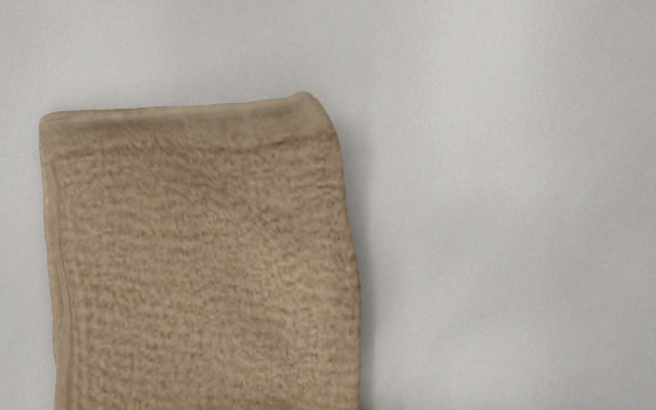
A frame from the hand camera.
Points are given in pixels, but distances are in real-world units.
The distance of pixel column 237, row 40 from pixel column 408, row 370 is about 19 cm.
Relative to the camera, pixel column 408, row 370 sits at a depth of 16 cm.
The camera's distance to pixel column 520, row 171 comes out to 15 cm.
